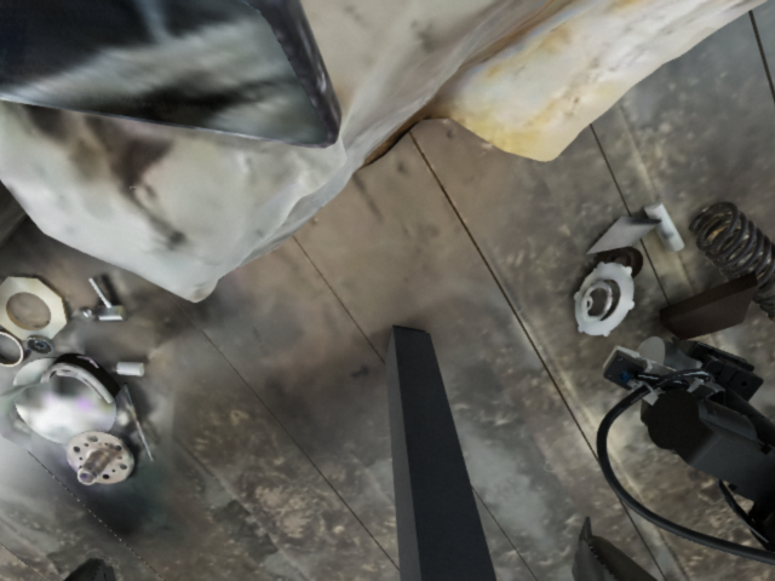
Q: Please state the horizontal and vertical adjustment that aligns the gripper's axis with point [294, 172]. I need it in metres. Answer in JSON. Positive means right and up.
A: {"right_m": -0.018, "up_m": 0.059}
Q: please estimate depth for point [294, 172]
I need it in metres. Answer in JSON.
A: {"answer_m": 0.160}
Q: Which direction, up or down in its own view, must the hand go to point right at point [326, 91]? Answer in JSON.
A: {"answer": "up"}
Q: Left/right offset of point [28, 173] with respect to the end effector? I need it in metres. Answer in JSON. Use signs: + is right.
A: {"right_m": -0.108}
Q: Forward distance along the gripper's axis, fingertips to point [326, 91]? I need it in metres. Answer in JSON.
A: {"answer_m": 0.068}
